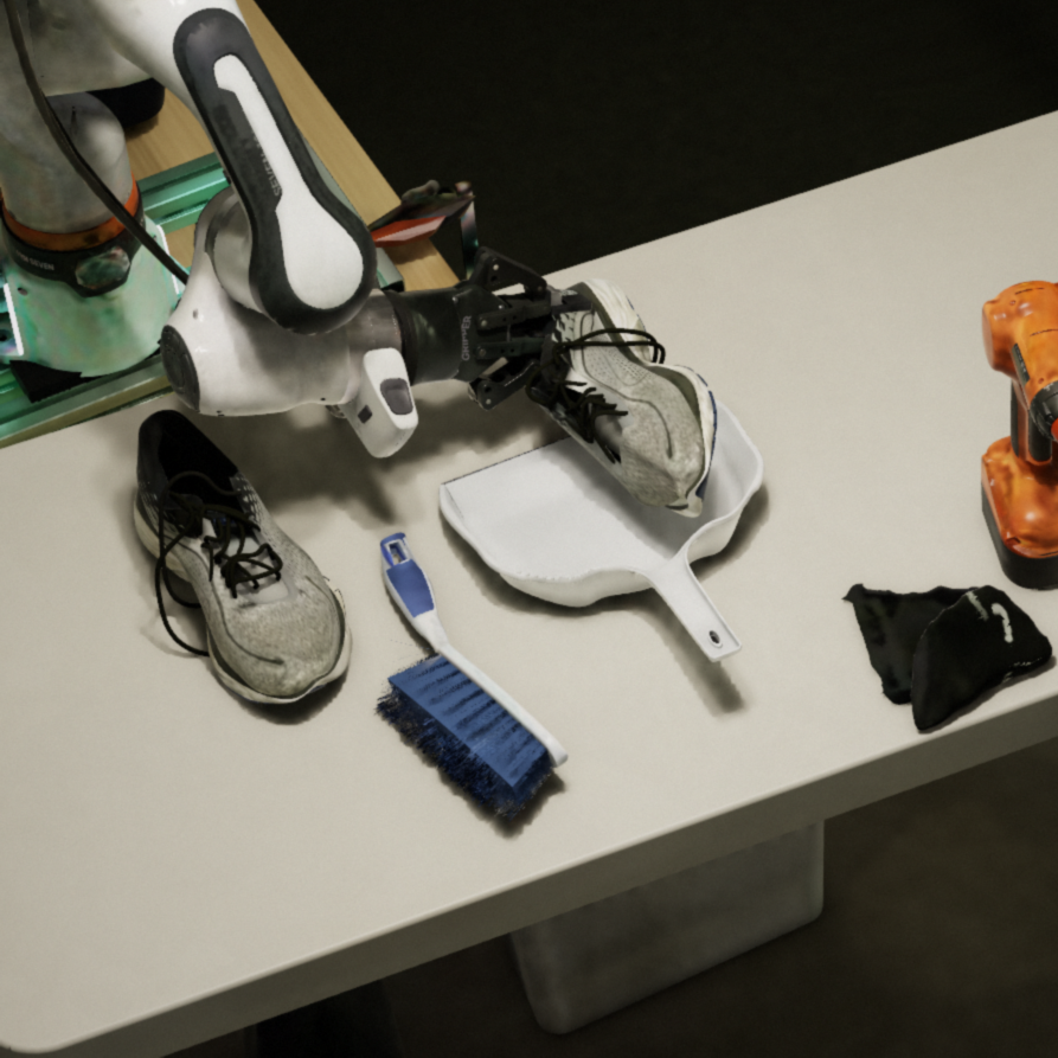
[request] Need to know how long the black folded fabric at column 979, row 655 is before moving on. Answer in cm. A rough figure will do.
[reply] ~11 cm
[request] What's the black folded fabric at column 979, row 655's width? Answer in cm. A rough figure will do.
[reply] ~7 cm
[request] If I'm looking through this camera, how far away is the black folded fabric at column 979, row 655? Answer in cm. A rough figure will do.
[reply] ~344 cm
